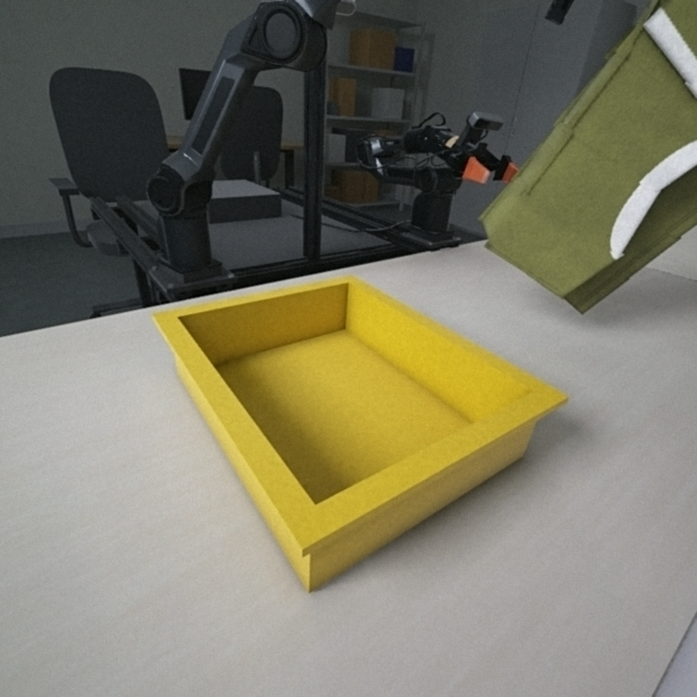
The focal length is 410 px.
the point at x=370, y=368 distance from the tub located at x=332, y=472: 18.4 cm.
spatial distance the point at x=112, y=441 to the point at x=695, y=137: 70.6 cm.
the tub located at x=332, y=472 camera distance: 38.4 cm.
d(the point at x=538, y=475, the point at x=216, y=157): 62.7 cm.
camera range to the point at x=216, y=157: 64.8 cm.
estimated depth of the point at x=358, y=241: 110.4 cm.
